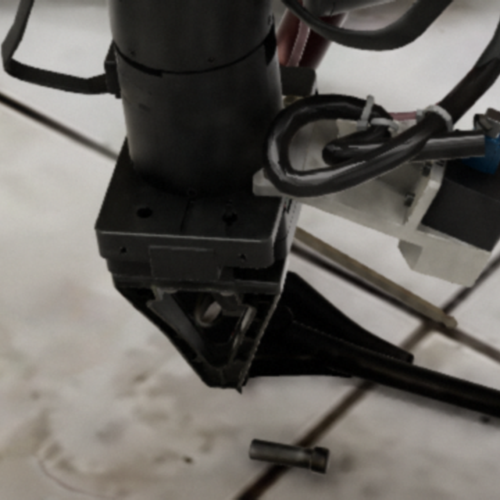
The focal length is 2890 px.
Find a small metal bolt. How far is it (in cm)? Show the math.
Location: (289, 457)
Endpoints: (250, 446), (329, 462)
Apparent size = sqrt((329 - 250)^2 + (462 - 446)^2) = 81 px
Real size ≈ 3.2 cm
Depth = focal length * real size / apparent size = 2890 * 3.2 / 81 = 114.2 cm
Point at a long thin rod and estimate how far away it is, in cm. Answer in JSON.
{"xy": [378, 278], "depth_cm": 122.7}
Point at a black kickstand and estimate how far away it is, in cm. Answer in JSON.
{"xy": [335, 339], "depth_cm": 118.5}
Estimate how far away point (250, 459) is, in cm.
115.0
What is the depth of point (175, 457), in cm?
115.1
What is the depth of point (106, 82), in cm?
103.4
